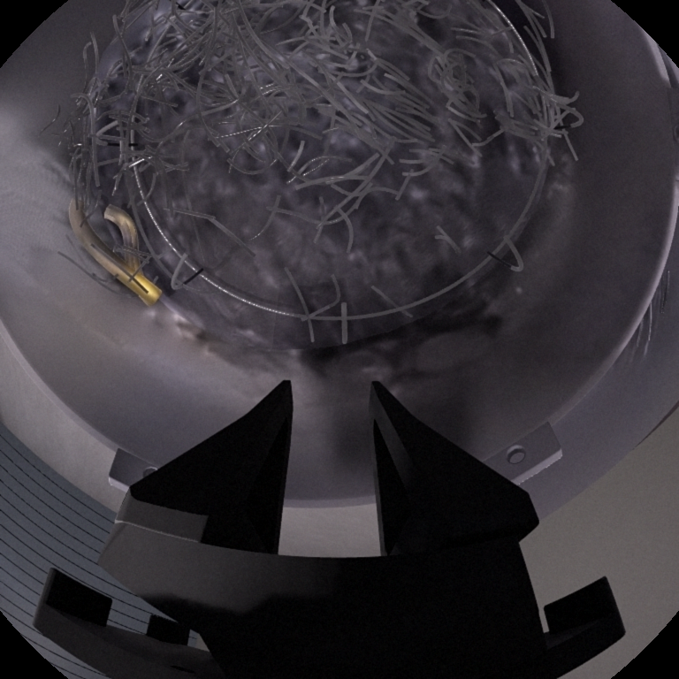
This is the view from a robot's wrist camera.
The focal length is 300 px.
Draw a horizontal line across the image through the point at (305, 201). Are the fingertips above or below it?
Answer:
below
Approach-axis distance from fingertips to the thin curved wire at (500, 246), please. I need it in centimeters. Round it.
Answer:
about 7 centimeters
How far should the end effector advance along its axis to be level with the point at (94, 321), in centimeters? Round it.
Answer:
about 5 centimeters
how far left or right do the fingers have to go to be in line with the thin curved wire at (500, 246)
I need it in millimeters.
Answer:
right: 101 millimeters
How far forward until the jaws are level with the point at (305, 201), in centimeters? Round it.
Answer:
about 8 centimeters
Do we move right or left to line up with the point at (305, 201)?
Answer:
left
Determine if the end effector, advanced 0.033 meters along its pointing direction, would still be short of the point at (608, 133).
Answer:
yes
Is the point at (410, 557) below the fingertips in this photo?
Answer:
yes
